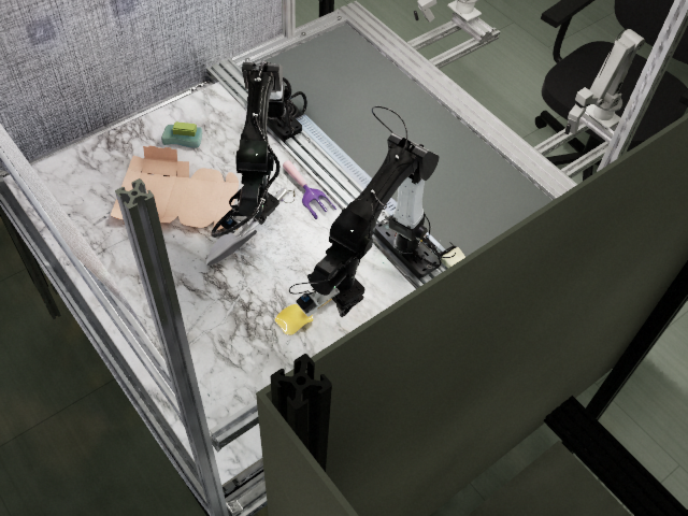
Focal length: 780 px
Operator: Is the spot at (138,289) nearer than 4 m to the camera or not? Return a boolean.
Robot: true
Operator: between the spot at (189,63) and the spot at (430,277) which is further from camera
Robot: the spot at (189,63)
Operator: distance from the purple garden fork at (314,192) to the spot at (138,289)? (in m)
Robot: 0.54 m
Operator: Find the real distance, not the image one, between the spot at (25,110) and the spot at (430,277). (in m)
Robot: 1.20 m
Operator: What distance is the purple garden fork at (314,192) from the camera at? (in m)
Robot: 2.16 m
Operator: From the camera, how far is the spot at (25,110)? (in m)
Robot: 2.14 m
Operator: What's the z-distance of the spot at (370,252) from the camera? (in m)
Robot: 2.07 m
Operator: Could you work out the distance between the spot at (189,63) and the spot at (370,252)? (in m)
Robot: 0.87 m
